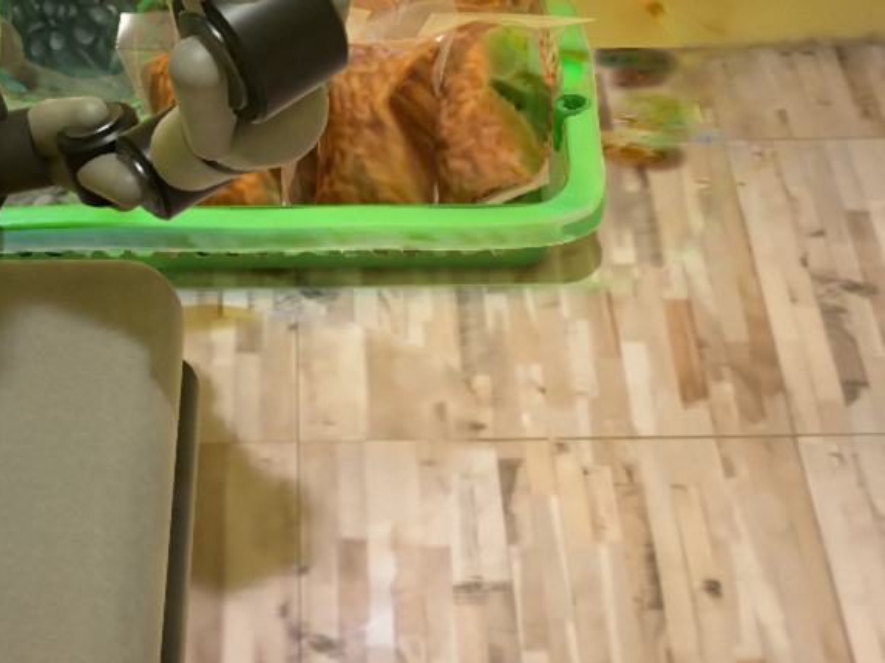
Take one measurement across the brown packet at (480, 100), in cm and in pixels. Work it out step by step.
Actual span: about 9.0 cm
Edges: (440, 89), (552, 121)
Span in the image = sqrt((552 - 440)^2 + (121 - 89)^2) = 116 px
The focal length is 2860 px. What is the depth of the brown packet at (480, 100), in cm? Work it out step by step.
Distance = focal length * actual span / span in the image = 2860 * 9.0 / 116 = 221.9 cm
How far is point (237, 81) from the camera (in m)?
1.568
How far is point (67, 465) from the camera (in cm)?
165.4
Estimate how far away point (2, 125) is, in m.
1.935
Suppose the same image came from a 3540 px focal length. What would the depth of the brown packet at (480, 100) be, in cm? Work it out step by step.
Distance = focal length * actual span / span in the image = 3540 * 9.0 / 116 = 274.7 cm
